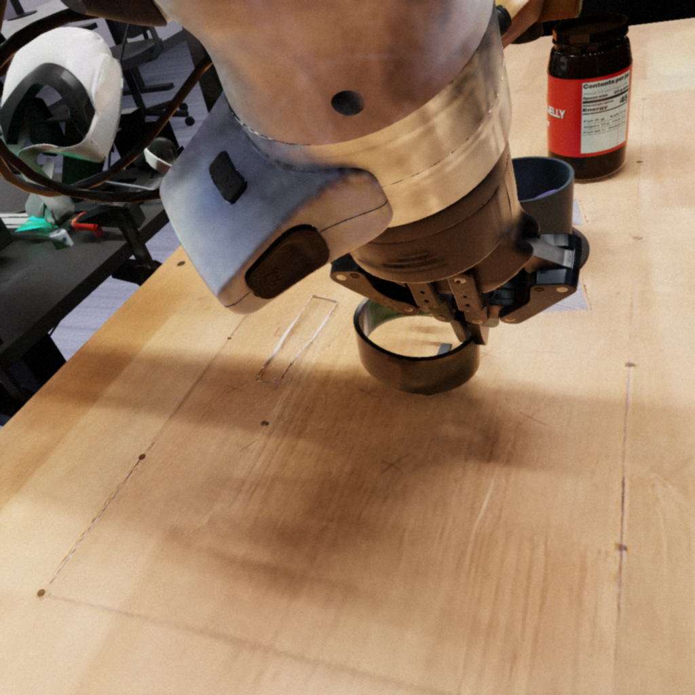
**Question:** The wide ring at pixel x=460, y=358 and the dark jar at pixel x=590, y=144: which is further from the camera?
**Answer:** the dark jar

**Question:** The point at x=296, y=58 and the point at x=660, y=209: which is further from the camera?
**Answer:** the point at x=660, y=209

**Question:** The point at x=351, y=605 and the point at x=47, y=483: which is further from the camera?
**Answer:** the point at x=47, y=483

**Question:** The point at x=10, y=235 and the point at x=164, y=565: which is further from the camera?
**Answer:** the point at x=10, y=235

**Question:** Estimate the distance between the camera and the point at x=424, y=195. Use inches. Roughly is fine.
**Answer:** 8 in

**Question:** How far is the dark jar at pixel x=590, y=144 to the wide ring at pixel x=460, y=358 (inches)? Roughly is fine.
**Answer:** 12 in

